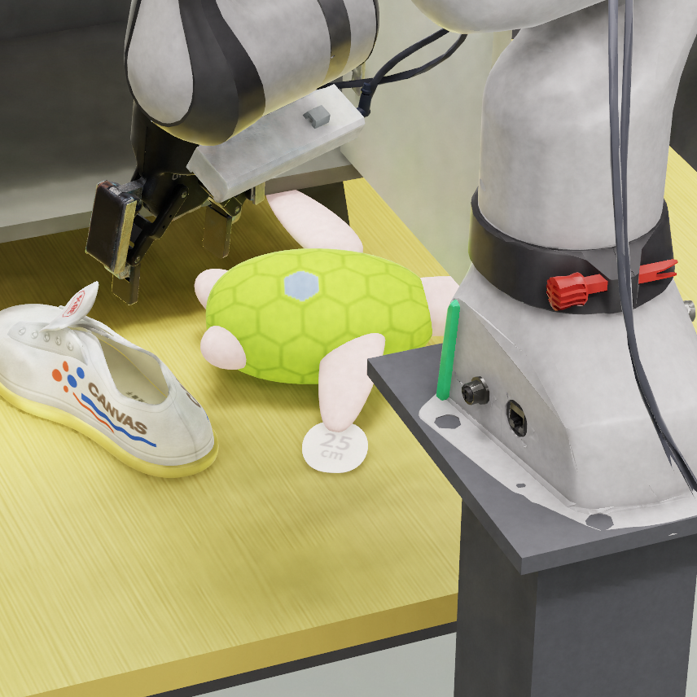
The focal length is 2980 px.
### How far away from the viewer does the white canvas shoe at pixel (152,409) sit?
It's 2.20 m away.

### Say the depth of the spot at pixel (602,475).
1.73 m, roughly.

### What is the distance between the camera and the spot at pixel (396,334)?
Estimated at 2.29 m.

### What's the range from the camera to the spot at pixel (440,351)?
About 1.89 m from the camera.

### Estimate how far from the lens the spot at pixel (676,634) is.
About 1.86 m.

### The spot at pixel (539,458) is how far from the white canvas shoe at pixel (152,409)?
0.51 m or so.

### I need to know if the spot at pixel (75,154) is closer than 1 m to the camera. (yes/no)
no

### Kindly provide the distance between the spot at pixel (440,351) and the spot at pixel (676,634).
I get 0.23 m.

